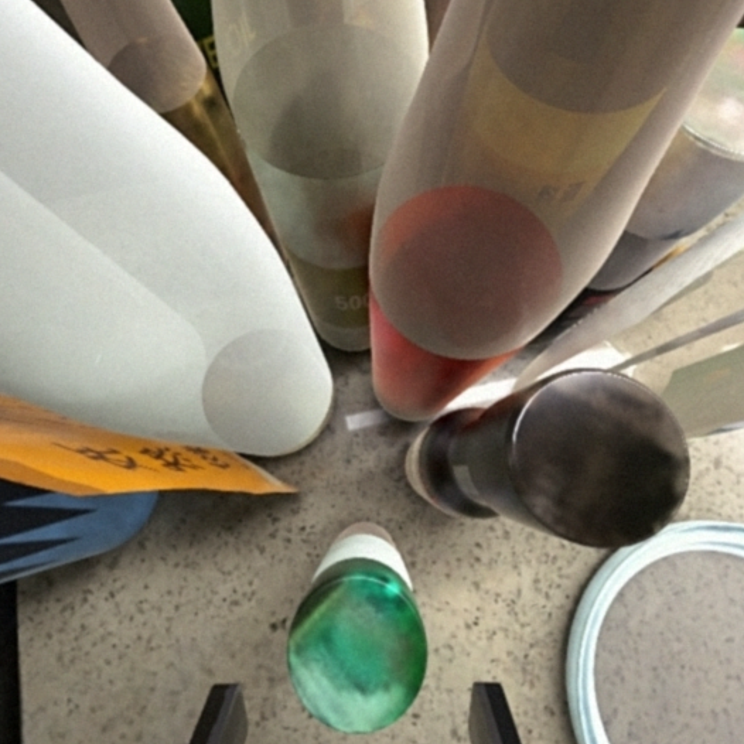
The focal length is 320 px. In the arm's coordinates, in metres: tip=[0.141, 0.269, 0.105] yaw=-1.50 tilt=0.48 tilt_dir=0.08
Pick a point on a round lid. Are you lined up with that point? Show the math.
Round lid: pixel (683, 719)
Where the gripper would land: (364, 614)
Gap right in the image ≈ 0.180 m
Gap up in the image ≈ -0.074 m
Image right, in the arm's axes = (cos(yaw), sin(yaw)) = (cos(-1.50), sin(-1.50)) = (0.071, -0.997)
Image up, in the arm's axes = (-sin(yaw), cos(yaw)) = (0.997, 0.071)
Move = gap right × image right + gap up × image up = 0.180 × (0.071, -0.997) + (-0.074) × (0.997, 0.071) = (-0.061, -0.185) m
New position = tip + move = (0.141, 0.269) + (-0.061, -0.185) = (0.080, 0.084) m
Distance to move = √((-0.061)² + (-0.185)²) = 0.195 m
Lined up (within 0.02 m)? 0.195 ≥ 0.02, so no
